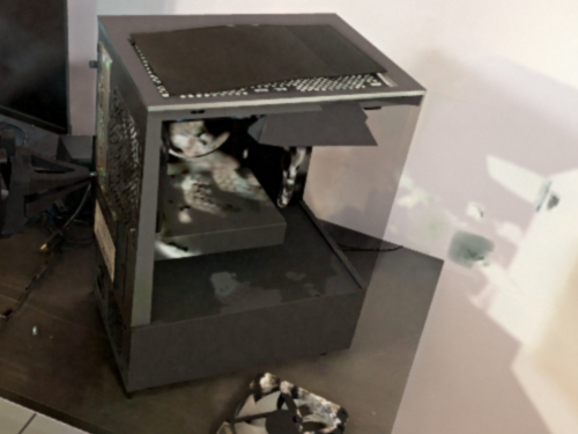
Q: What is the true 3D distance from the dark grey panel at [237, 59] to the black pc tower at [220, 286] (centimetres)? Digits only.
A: 28.1
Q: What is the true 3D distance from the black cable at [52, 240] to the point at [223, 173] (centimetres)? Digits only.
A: 27.7
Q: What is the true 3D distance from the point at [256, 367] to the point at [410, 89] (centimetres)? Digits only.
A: 40.6
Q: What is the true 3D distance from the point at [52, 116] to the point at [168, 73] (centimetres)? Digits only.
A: 48.0
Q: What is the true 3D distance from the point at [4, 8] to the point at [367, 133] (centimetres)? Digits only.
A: 57.9
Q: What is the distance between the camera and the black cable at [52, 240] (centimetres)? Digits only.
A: 113.3
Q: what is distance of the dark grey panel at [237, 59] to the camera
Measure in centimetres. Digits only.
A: 83.3
